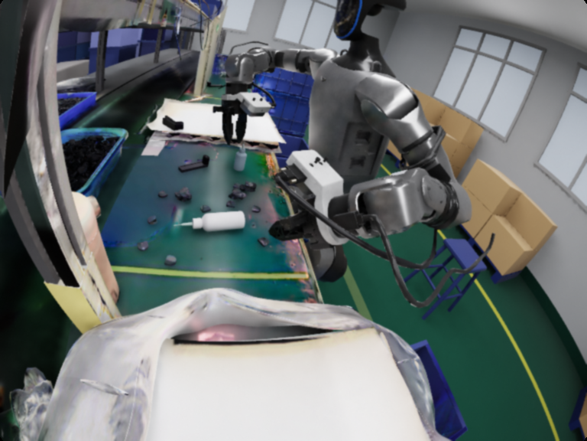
how far is it the spot at pixel x=406, y=357 to the white squeeze bottle @ x=234, y=217
Measure in inches. Answer: Somewhere around 14.2 inches.
depth of the spot at pixel x=406, y=357
Measure in inches. Answer: Looks like 11.7 inches.
The white squeeze bottle @ x=234, y=217 — depth? Measure in inches. Answer: Somewhere near 17.2 inches.
Estimate how far from the lens the spot at pixel x=235, y=240 is. Measure in inches. Answer: It's roughly 17.3 inches from the lens.
Please determine how far apart the spot at pixel x=123, y=150 and the spot at pixel x=265, y=208 are. Measure in inches. Answer: 17.5 inches or so.
Hey, which is nearer the camera, the spot at pixel x=123, y=150 or the spot at pixel x=352, y=429? Answer: That would be the spot at pixel x=352, y=429.
From the camera's point of view, which is nearer: the spot at pixel x=73, y=228 or the spot at pixel x=214, y=156? Answer: The spot at pixel x=73, y=228 sits closer.
